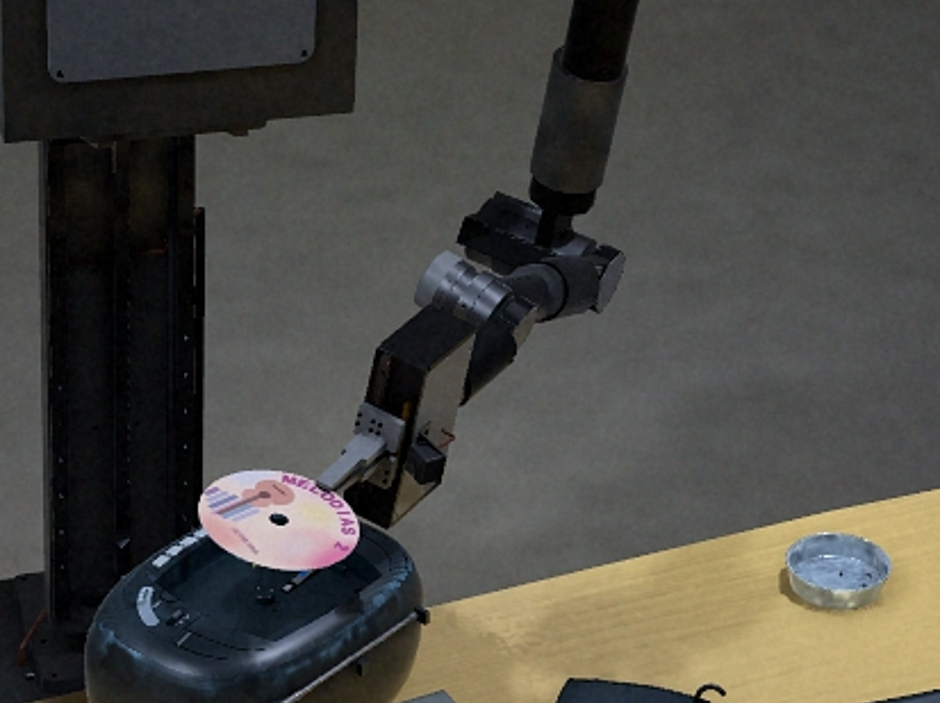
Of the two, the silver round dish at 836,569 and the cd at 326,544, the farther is the silver round dish.
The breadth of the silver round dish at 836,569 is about 0.08 m.
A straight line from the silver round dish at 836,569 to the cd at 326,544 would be 0.62 m long.
